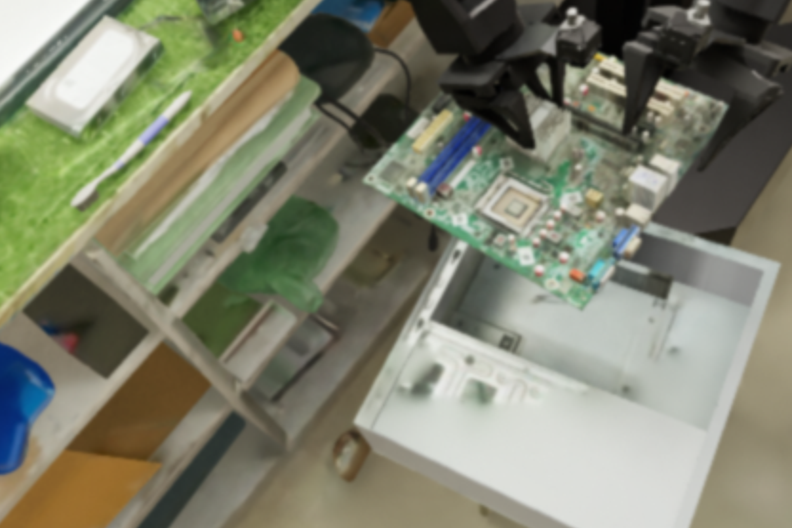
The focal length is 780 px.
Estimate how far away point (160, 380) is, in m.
1.243
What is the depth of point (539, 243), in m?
0.672
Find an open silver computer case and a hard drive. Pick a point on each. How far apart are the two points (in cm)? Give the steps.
Open silver computer case: pixel (469, 366), depth ≈ 86.7 cm
Hard drive: pixel (90, 107), depth ≈ 84.2 cm
Difference in the image plane ≈ 50.1 cm
Depth difference = 86.7 - 84.2 = 2.5 cm
Distance = √(difference in the image plane² + depth difference²) = √(50.1² + 2.5²) = 50.2 cm
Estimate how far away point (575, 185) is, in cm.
69.8
